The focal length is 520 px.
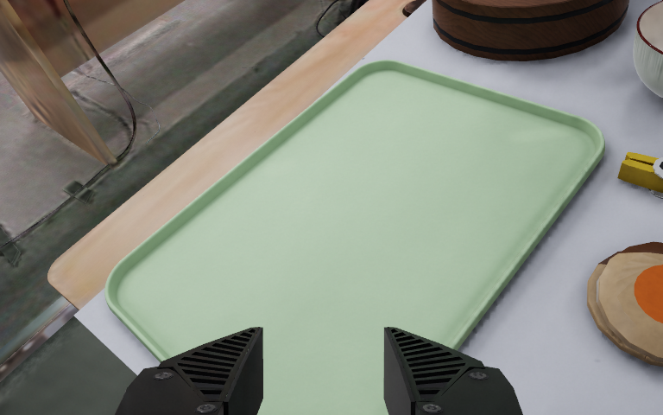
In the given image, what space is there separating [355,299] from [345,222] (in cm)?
7.6

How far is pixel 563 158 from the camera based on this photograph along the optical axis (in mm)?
432

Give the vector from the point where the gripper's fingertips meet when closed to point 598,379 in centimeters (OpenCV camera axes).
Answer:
(16.3, 4.5, 11.5)

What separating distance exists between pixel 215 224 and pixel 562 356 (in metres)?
0.292

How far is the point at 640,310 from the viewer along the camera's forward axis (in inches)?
12.21

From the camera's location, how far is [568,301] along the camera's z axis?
1.147ft

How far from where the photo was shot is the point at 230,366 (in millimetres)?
156

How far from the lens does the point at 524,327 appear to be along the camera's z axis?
13.51 inches

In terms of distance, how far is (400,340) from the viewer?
181 mm

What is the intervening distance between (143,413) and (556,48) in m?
0.524

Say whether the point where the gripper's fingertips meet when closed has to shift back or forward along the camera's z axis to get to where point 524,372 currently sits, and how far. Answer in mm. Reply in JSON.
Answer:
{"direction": "forward", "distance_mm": 127}

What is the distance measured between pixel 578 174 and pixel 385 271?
17.8cm

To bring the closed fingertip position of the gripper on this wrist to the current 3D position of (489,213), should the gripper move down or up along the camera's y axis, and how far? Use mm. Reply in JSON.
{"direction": "up", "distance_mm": 54}

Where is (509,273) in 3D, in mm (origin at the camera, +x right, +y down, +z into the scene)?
(123, 46, 359)

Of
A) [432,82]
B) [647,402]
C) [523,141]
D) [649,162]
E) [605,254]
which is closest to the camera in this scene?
[647,402]

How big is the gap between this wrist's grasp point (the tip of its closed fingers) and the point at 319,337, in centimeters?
17.1

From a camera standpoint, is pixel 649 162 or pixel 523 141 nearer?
pixel 649 162

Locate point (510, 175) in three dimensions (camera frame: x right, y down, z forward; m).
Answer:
(0.149, -0.027, 0.432)

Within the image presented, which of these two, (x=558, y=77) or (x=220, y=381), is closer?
(x=220, y=381)

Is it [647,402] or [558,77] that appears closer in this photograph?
[647,402]

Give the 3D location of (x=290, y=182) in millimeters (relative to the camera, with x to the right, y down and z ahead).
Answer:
(-38, -23, 477)

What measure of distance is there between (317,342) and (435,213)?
14.1 cm

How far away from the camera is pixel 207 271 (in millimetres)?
425

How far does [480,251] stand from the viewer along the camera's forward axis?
38.7cm

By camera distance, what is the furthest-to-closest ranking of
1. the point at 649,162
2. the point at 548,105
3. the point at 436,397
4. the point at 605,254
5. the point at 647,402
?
the point at 548,105
the point at 649,162
the point at 605,254
the point at 647,402
the point at 436,397

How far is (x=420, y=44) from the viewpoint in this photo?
598 millimetres

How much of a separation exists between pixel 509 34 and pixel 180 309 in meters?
0.405
